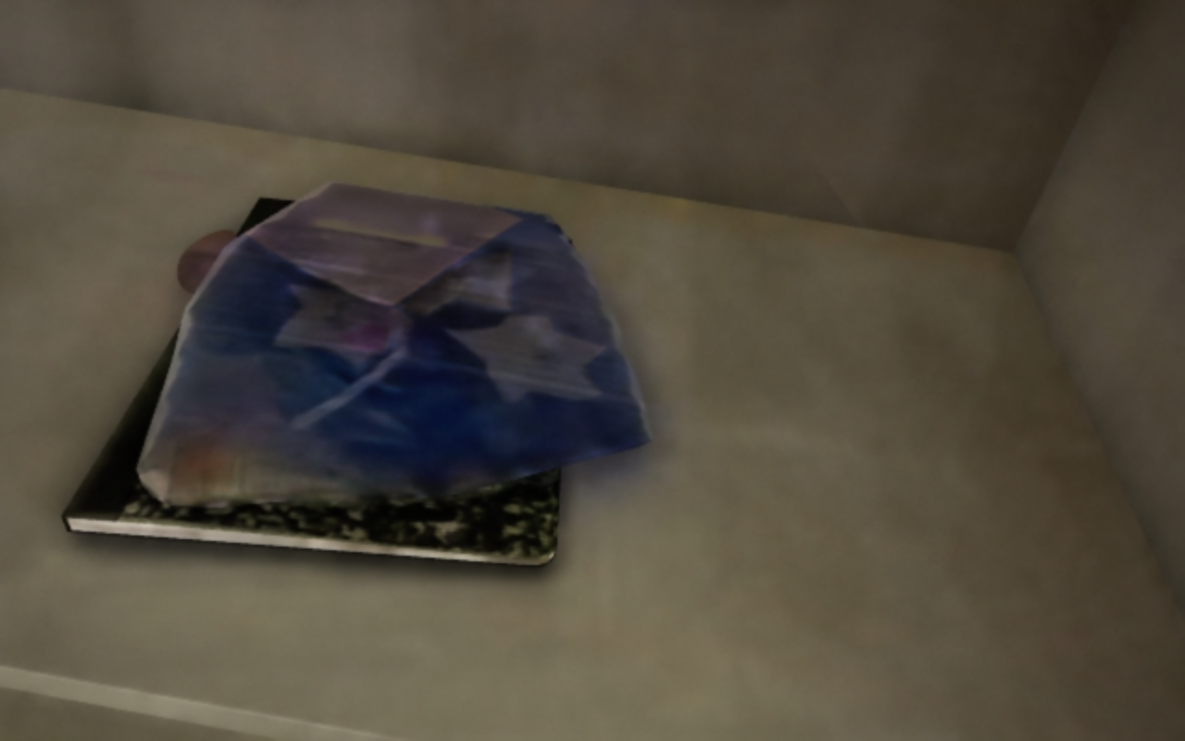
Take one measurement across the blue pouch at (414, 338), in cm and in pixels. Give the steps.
Real size ≈ 20.7 cm
Edges: (176, 348), (619, 331)
Size in the image = √((619 - 176)² + (348 - 331)²) = 443 px
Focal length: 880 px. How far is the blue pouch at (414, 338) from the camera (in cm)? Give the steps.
Depth = focal length · real size / size in the image = 880 · 20.7 / 443 = 41.1 cm
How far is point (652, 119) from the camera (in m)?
0.57
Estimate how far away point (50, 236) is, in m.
0.49
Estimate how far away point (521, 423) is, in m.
0.38
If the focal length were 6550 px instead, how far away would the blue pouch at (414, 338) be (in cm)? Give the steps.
Depth = focal length · real size / size in the image = 6550 · 20.7 / 443 = 306.1 cm
